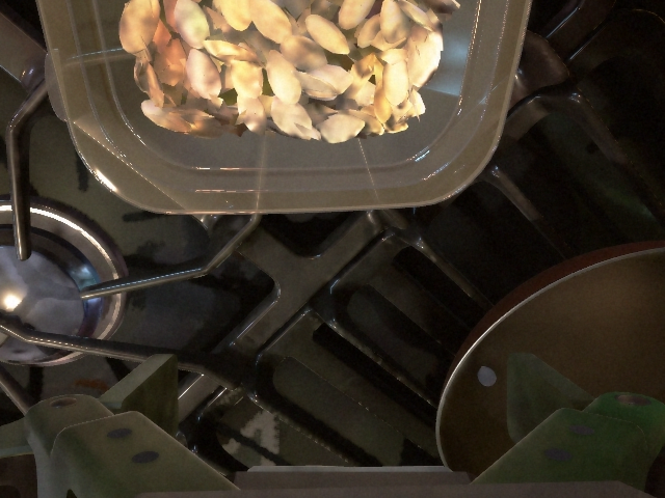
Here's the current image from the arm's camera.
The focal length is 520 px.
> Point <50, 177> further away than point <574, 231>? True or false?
false
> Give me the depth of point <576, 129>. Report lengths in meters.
0.314
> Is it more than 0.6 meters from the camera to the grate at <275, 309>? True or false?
false
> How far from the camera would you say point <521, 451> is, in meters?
0.063
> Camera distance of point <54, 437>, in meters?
0.077
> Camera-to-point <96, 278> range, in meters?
0.288
